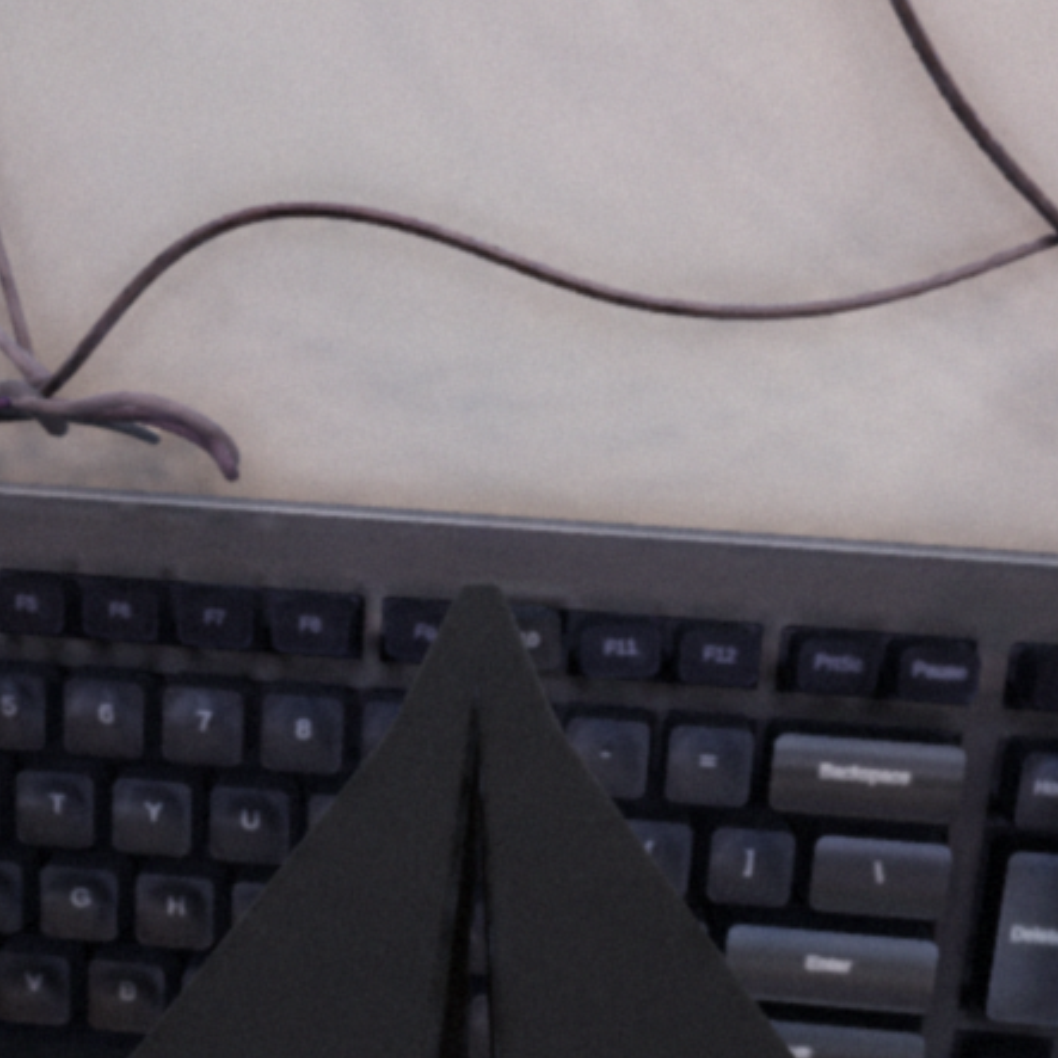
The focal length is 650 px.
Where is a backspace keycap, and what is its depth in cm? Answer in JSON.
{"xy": [841, 767], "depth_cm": 12.0}
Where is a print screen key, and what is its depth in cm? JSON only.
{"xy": [851, 660], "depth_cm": 11.8}
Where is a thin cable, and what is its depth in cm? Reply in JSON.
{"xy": [56, 411], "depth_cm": 11.4}
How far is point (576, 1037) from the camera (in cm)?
3.6
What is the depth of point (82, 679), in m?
0.12
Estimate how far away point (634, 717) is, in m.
0.12
